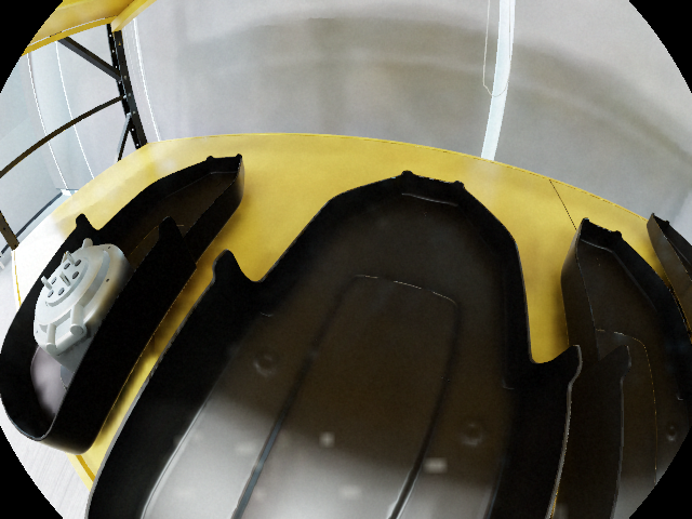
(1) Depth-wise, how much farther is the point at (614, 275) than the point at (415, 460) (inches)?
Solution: It's 2.4 inches deeper.
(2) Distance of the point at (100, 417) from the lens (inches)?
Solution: Depth: 3.0 inches.
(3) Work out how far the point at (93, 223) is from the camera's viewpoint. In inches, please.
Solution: It's 10.2 inches away.
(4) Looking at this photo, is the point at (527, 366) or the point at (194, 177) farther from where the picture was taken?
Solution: the point at (194, 177)
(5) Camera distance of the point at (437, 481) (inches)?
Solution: Around 3.0 inches.
